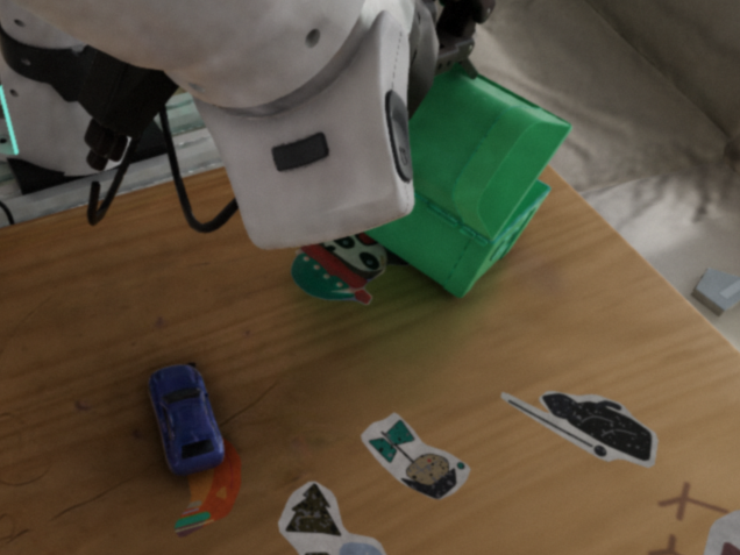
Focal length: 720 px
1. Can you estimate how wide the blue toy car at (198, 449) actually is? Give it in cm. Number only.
3.2
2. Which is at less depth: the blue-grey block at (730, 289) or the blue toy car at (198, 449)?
blue toy car
